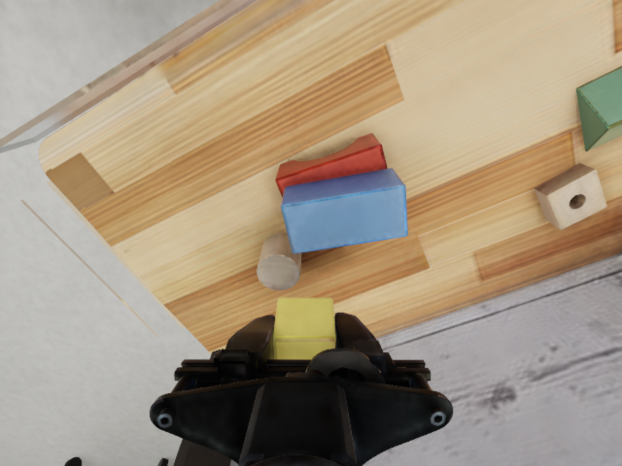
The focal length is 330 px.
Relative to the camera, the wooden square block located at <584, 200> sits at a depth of 20.3cm.
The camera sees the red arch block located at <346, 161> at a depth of 17.5cm.
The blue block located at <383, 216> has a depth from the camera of 15.9cm.
